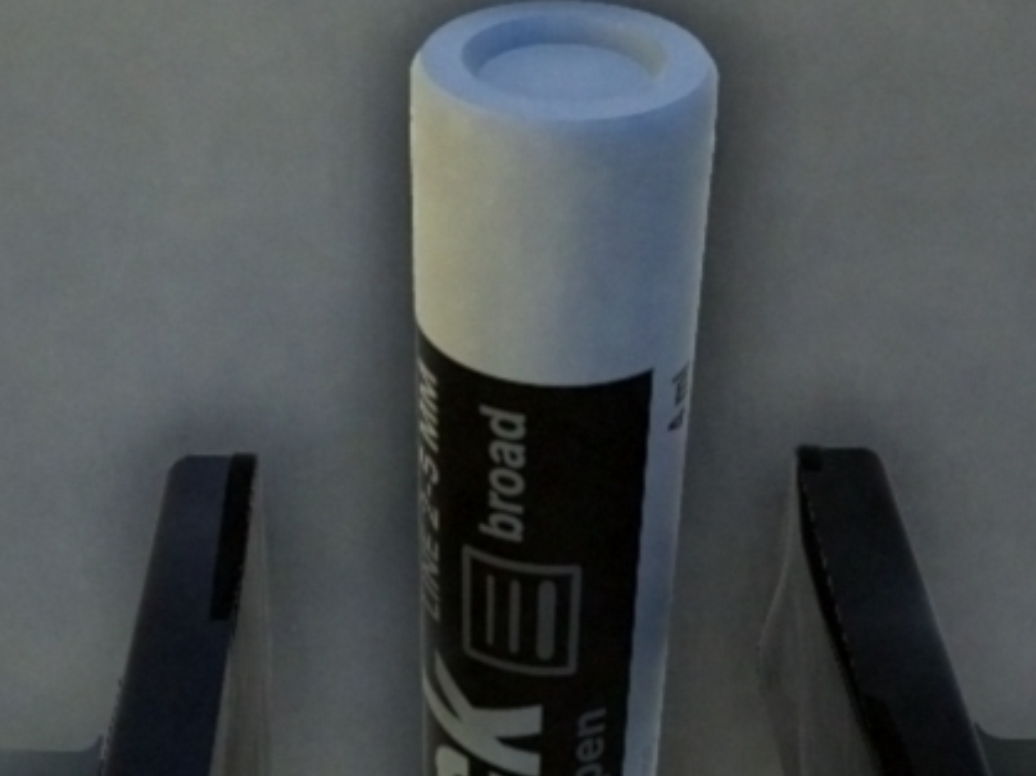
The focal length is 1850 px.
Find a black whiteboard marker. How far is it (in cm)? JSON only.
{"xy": [579, 312], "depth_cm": 11.0}
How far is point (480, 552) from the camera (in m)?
0.121
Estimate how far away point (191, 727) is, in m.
0.105
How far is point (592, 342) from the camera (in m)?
0.111
